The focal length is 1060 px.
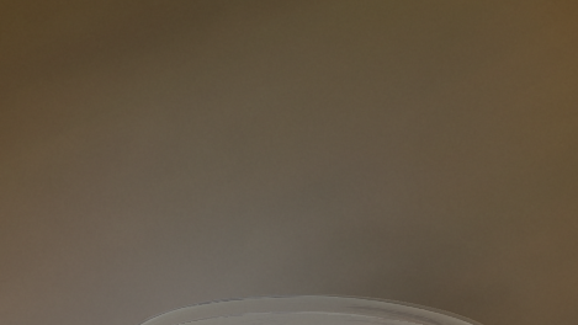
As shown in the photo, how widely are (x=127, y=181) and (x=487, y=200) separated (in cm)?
4.6

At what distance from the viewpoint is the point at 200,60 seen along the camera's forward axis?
14.1 cm

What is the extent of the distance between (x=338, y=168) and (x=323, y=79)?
0.013 meters

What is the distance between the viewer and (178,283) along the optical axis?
131 mm

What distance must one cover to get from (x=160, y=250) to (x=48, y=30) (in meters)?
0.035

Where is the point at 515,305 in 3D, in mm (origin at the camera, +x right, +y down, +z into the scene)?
(28, 18, 130)

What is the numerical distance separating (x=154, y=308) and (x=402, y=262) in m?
0.031

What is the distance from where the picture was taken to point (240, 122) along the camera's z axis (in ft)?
0.453

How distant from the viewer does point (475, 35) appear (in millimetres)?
143

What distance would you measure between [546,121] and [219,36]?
0.045 metres

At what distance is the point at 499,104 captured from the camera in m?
0.139

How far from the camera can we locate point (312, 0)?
144 millimetres

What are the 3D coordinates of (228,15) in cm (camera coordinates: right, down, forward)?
(-0.8, -2.0, 14.4)

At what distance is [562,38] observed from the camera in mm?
142

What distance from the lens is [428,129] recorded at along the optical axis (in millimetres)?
138

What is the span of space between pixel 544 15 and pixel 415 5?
0.018 m

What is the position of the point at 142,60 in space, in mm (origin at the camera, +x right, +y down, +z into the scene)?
(-20, -14, 141)

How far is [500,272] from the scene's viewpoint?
131mm
